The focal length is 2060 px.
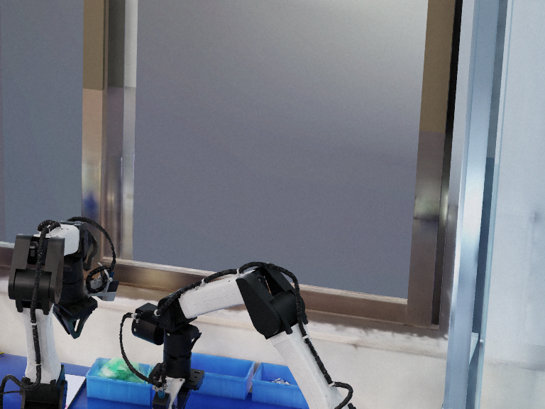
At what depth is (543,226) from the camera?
4.115 m

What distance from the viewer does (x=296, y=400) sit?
4275 millimetres

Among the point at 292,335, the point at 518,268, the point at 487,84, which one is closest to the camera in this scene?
the point at 487,84

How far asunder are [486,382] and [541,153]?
1.688ft

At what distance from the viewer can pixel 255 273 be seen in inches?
156.03

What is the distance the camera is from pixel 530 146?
4053mm

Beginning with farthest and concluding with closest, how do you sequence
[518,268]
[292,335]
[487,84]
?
1. [518,268]
2. [292,335]
3. [487,84]

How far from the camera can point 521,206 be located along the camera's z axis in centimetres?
410.8

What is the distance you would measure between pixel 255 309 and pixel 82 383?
22.79 inches

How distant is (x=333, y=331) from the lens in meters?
4.319

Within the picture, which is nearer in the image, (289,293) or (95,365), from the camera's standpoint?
(289,293)

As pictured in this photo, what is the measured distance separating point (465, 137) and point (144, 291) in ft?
3.749

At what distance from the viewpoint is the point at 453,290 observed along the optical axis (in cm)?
357.4

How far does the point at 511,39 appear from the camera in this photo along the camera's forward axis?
397.3 centimetres

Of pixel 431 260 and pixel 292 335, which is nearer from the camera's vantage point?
pixel 292 335

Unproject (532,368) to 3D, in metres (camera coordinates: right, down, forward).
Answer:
(0.533, 0.337, 4.220)

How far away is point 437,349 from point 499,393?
155 mm

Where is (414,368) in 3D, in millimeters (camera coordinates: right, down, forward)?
(294, 339, 4273)

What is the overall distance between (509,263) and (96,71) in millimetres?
931

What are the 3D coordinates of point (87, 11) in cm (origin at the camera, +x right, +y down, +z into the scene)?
(-37.6, -39.1, 418.4)

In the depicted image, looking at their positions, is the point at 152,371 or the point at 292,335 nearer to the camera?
the point at 292,335

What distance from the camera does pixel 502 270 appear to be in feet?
13.694

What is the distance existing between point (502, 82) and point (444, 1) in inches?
8.64
